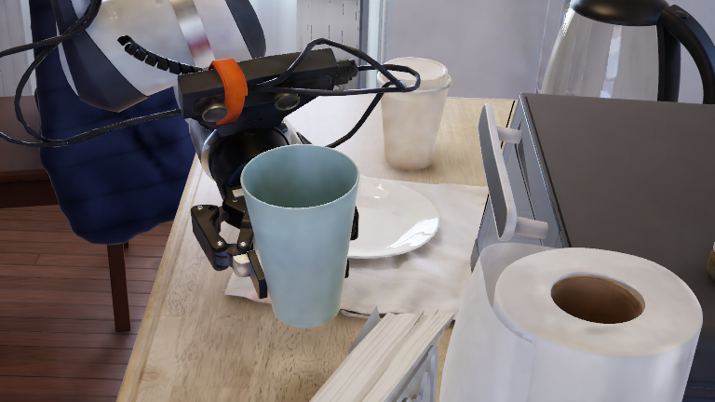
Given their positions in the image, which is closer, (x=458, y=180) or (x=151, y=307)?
(x=151, y=307)

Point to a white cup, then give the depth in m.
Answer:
[417,132], 1.145 m

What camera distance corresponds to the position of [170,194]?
1821mm

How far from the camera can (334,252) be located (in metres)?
0.727

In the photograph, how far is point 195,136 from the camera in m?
0.905

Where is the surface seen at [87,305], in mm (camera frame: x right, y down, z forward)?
(-682, 264, 2435)

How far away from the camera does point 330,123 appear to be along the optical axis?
4.228 feet

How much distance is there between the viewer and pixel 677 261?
2.051ft

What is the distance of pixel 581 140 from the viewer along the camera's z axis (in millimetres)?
783

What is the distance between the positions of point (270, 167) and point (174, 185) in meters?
1.090

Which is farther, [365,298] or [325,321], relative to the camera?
[365,298]

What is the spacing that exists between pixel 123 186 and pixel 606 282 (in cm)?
144.0

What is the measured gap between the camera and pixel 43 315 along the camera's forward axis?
239.0 centimetres

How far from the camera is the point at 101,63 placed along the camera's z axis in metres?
0.854

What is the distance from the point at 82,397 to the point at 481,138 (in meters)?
1.589

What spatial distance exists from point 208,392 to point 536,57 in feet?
5.239

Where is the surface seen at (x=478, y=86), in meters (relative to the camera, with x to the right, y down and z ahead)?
(0.284, -0.269, 2.259)

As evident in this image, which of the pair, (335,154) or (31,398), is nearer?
(335,154)
